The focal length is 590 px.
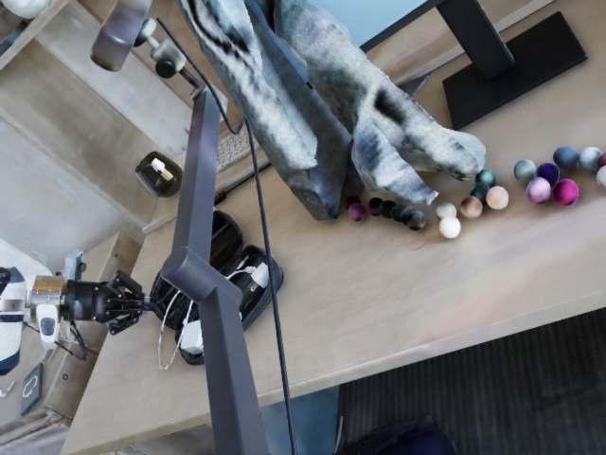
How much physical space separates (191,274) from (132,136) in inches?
46.72

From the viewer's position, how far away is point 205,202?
1.582 feet

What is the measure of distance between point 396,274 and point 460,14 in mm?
377

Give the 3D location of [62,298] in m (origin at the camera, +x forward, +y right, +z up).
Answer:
(1.053, -0.431, -0.127)

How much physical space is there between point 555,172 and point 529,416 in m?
0.853

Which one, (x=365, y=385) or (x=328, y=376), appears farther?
(x=365, y=385)

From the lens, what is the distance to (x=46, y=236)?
1.960 metres

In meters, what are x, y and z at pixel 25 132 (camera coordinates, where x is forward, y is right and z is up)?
(1.255, -0.594, 0.203)

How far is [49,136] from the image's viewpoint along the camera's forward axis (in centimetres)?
130.2

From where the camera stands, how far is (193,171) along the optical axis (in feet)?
1.654

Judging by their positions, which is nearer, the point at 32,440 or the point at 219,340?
the point at 219,340

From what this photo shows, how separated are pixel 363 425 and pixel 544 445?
50.7cm

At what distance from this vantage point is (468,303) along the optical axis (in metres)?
0.674

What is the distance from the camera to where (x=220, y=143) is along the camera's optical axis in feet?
4.636

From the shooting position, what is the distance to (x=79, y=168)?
133.3cm

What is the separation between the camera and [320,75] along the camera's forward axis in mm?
764

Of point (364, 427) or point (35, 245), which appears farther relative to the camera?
point (35, 245)
